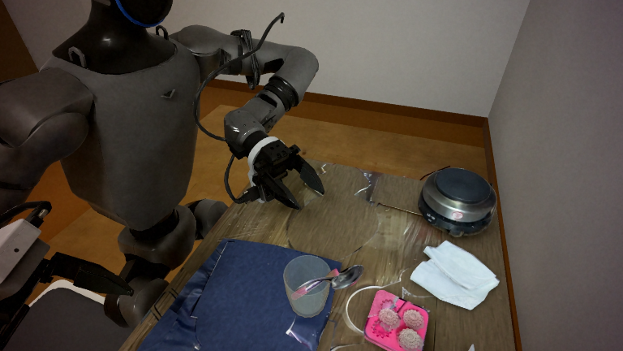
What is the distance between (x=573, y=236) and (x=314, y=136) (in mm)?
1642

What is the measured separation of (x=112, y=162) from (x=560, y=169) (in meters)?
1.290

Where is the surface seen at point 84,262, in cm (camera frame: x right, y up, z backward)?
(-21.8, -8.3, -31.8)

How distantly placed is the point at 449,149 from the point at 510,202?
75.1 centimetres

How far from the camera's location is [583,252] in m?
0.885

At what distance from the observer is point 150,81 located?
1.446ft

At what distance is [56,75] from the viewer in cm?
37.0

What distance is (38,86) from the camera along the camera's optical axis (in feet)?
1.159

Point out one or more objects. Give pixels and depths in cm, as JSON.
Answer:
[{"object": "silver spoon", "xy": [348, 275], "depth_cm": 45.2}, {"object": "white crumpled tissue", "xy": [466, 282], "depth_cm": 56.1}, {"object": "pink silicone flower mould", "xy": [376, 327], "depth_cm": 50.6}, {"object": "small electric hot plate", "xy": [444, 201], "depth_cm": 63.9}]

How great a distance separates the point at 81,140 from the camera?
390 mm

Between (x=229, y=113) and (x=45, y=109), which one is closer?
(x=45, y=109)

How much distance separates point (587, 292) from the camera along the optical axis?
0.832 meters

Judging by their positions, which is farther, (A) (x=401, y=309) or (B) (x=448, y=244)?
(B) (x=448, y=244)

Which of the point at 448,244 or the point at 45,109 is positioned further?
the point at 448,244

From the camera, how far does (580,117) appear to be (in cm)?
105.5

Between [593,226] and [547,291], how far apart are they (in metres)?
0.283

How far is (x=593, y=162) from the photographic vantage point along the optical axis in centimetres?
92.8

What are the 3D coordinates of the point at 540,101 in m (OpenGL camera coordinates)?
(0.987, 0.320, -1.428)
